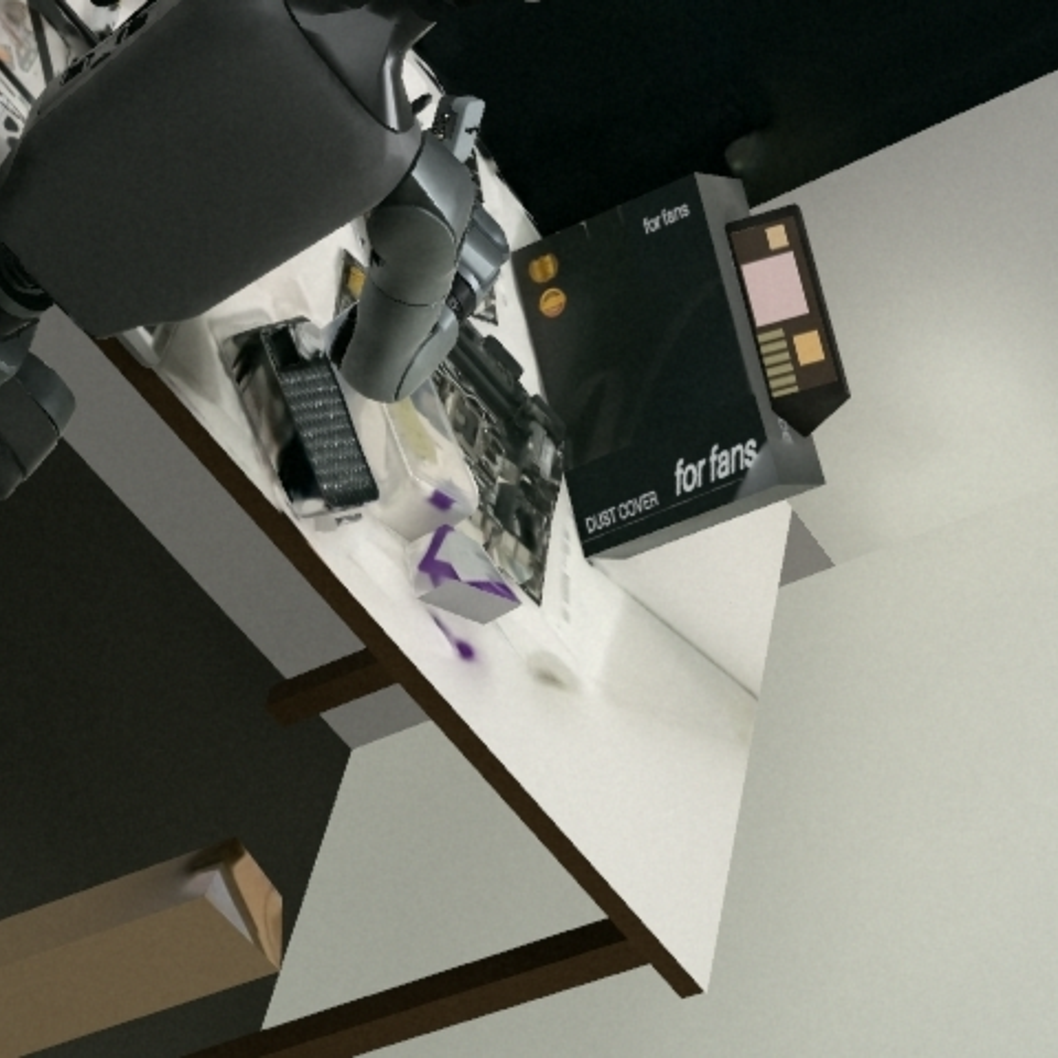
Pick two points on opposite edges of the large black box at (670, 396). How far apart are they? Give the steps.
Real size ~ 34.3 cm
Opposite edges: (617, 205), (707, 528)
Size in the image = sqrt((707 - 617)**2 + (528 - 205)**2) = 335 px
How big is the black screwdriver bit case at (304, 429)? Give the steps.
Real size ~ 17.2 cm
Opposite edges: (266, 324), (335, 513)
Size in the image = sqrt((335 - 266)**2 + (513 - 324)**2) = 201 px
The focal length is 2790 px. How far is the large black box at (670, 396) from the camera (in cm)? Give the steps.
Distance = focal length * real size / size in the image = 2790 * 34.3 / 335 = 285.7 cm
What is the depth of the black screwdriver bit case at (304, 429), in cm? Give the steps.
Distance = focal length * real size / size in the image = 2790 * 17.2 / 201 = 238.7 cm
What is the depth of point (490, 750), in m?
2.541
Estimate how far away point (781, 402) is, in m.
2.728
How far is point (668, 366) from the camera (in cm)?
277.1
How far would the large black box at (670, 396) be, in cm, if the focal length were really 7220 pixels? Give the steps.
Distance = focal length * real size / size in the image = 7220 * 34.3 / 335 = 739.2 cm
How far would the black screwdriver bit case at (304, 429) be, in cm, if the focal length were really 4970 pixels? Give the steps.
Distance = focal length * real size / size in the image = 4970 * 17.2 / 201 = 425.3 cm
